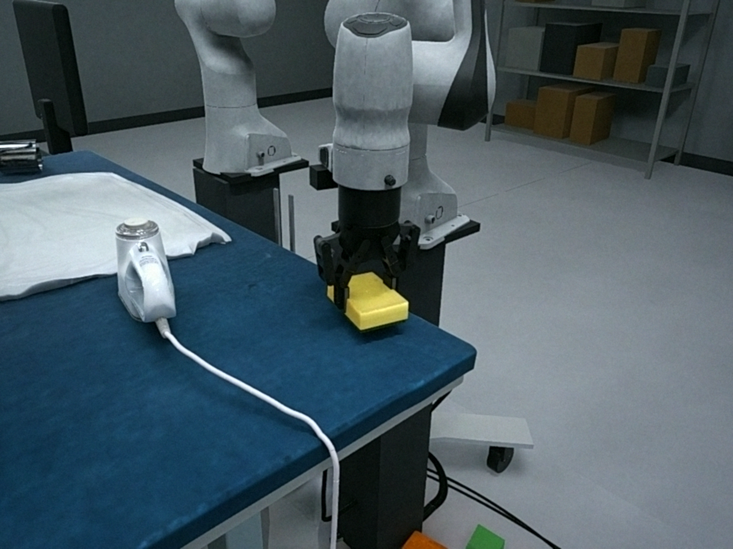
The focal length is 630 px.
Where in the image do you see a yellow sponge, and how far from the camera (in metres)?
(372, 302), 0.778 metres

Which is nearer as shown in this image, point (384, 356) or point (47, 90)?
point (384, 356)

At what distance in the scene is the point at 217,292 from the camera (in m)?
0.891

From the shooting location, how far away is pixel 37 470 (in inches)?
22.59

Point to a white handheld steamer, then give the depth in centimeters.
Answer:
[146,280], 72.9 centimeters

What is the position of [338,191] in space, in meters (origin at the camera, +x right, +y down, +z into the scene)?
(-0.032, -0.098, 0.736)

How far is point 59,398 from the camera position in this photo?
2.193ft

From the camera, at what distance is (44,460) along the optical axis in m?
0.586

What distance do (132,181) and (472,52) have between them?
871 mm

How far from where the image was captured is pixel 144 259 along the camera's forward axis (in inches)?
30.31

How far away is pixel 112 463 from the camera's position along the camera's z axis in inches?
22.99

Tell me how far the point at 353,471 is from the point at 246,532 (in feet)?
1.812

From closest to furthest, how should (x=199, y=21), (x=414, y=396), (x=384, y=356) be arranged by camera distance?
(x=414, y=396)
(x=384, y=356)
(x=199, y=21)

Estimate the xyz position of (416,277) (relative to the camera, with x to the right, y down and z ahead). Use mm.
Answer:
(86, 4, 1068)

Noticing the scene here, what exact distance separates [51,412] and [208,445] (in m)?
0.179

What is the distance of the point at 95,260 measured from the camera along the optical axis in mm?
950

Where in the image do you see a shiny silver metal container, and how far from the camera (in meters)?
(16, 161), 1.329 meters

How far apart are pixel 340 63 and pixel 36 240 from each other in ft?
2.092

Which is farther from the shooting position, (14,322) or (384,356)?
(14,322)

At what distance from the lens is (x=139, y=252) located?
0.795 meters
